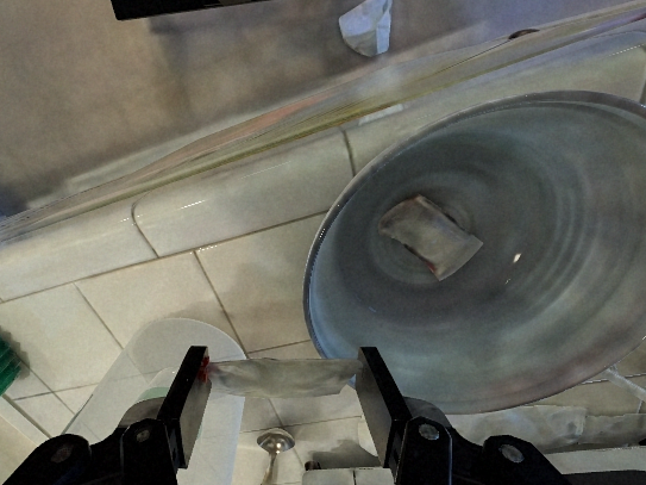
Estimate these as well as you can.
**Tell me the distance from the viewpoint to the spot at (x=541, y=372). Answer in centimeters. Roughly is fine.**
20cm

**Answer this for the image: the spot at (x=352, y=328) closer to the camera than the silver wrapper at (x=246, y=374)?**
no

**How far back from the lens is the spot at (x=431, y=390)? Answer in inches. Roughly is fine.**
8in

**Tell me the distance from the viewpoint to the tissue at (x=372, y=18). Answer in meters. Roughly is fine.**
0.93m

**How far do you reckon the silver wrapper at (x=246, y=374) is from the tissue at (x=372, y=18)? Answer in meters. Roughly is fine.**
1.04m

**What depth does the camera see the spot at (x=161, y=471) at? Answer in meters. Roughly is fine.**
0.07m

